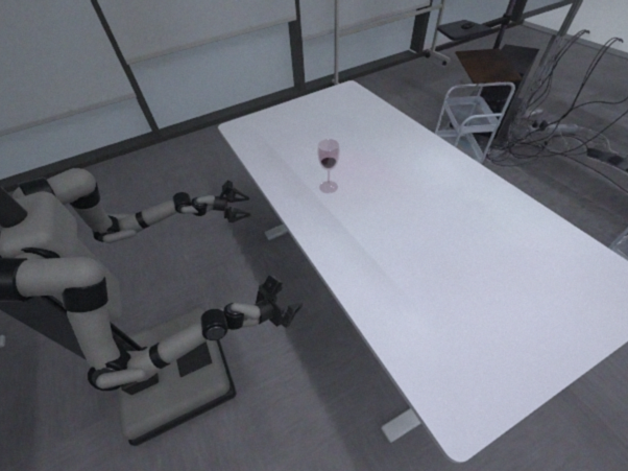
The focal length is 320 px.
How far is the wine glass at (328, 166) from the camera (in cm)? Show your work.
Actual size ≈ 20.4 cm
Edge pixels: (328, 139), (328, 193)
Size in pixels = 193 - 139 = 54 px
Distance from the camera = focal length * actual size / size in pixels = 320 * 20.4 / 54 = 120.9 cm
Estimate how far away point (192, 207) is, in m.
1.206
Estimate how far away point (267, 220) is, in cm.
227.8
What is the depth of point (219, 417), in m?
1.511
